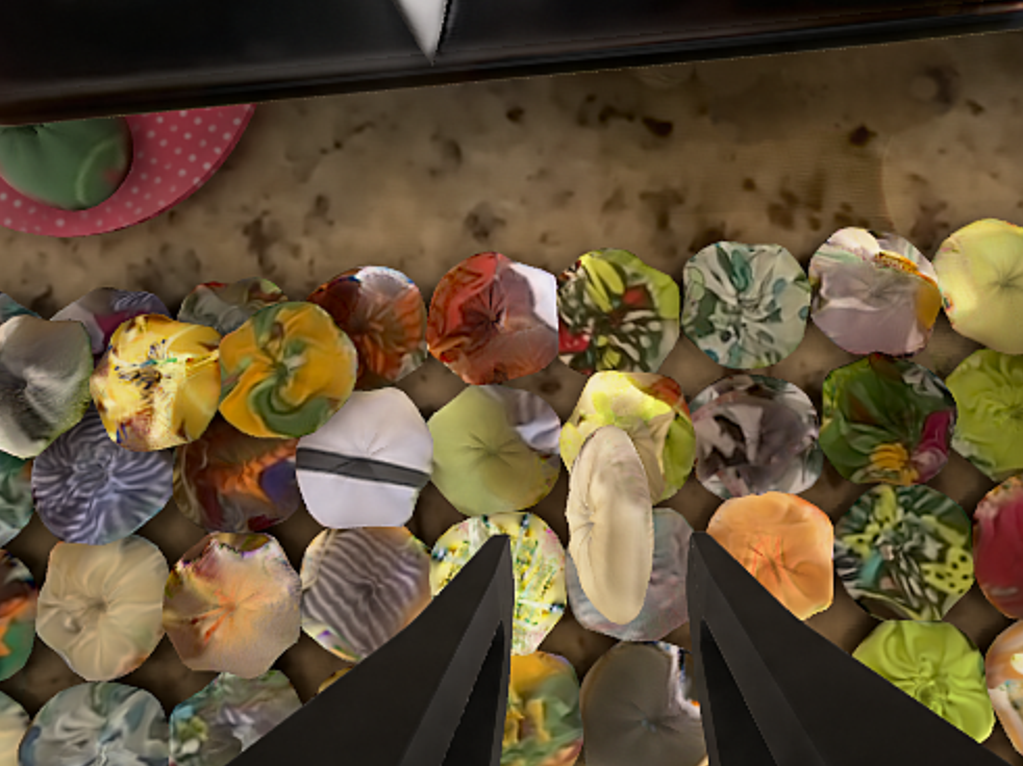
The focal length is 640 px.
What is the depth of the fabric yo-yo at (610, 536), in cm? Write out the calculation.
Actual size ≈ 4.5 cm
Opposite edges: (602, 427), (617, 624)
Size in the image = √((617 - 602)² + (624 - 427)²) = 198 px
Depth = focal length × actual size / size in the image = 640 × 4.5 / 198 = 14.5 cm
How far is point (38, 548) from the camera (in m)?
0.175
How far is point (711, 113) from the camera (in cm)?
18.8
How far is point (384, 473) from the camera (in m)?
0.169
